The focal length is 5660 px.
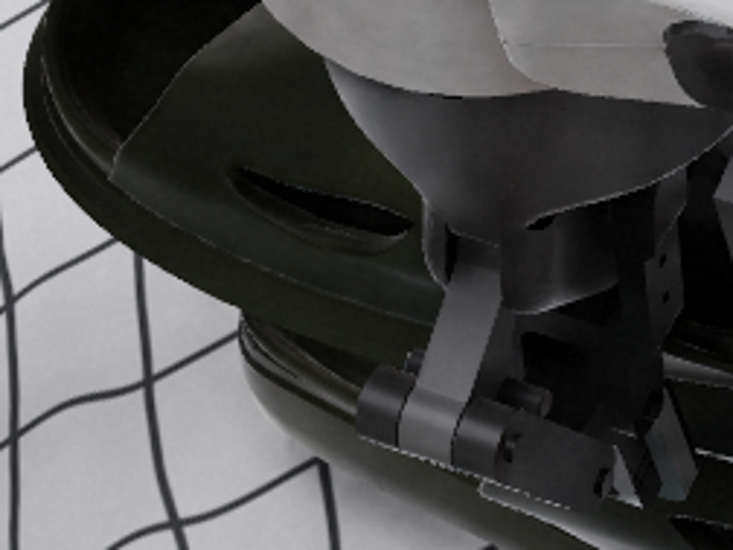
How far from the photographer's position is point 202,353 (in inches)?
47.03

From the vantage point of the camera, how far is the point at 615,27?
2.587 ft

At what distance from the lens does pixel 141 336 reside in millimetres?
1210

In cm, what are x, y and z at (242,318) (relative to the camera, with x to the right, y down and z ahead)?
(-2.5, 0.9, 114.3)

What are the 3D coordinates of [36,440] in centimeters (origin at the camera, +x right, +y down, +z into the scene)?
(-7.0, 3.5, 120.7)

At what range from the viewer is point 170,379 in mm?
1195

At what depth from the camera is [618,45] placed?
0.793 metres

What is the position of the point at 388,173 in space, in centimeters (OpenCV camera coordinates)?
(0.4, -1.8, 99.2)

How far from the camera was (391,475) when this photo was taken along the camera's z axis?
1113 millimetres

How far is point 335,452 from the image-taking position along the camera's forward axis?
112.8 centimetres

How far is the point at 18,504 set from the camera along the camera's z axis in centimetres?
119.7

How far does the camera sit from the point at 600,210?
887 millimetres
